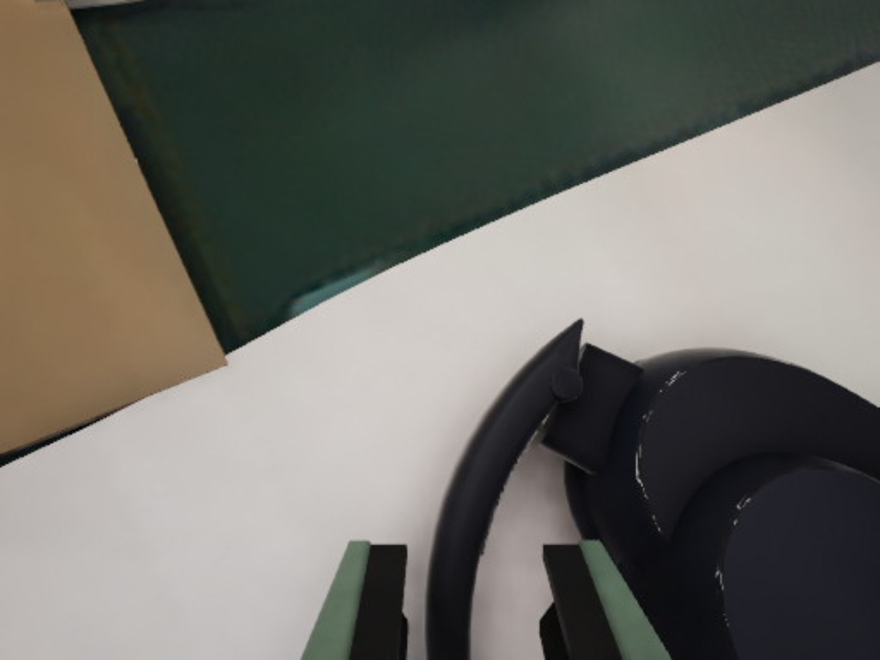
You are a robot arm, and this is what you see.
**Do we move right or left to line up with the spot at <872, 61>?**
It's right for the spot at <872, 61>.

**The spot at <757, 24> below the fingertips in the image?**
No.

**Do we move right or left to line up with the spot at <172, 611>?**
It's left for the spot at <172, 611>.

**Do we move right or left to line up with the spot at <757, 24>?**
It's right for the spot at <757, 24>.

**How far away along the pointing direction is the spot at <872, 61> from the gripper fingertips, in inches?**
6 in in the pointing direction.

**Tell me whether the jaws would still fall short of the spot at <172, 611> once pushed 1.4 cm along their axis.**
yes

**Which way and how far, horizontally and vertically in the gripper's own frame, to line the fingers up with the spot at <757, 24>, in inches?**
Shift 4 in right and 5 in up.

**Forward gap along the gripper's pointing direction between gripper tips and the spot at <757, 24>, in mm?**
146 mm along the approach axis.

